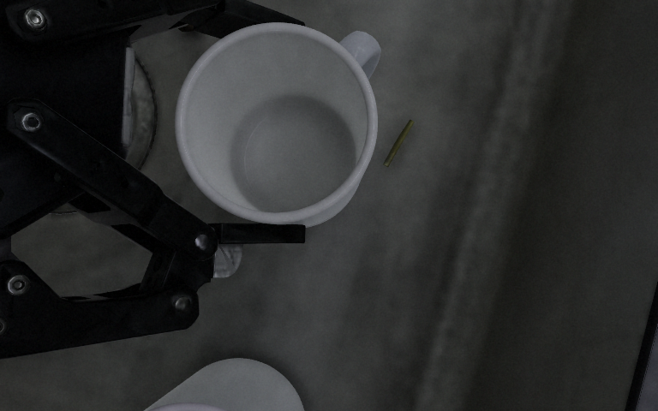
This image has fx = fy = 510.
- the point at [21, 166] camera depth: 12.7 cm
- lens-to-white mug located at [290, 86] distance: 22.9 cm
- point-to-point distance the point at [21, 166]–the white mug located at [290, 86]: 12.7 cm
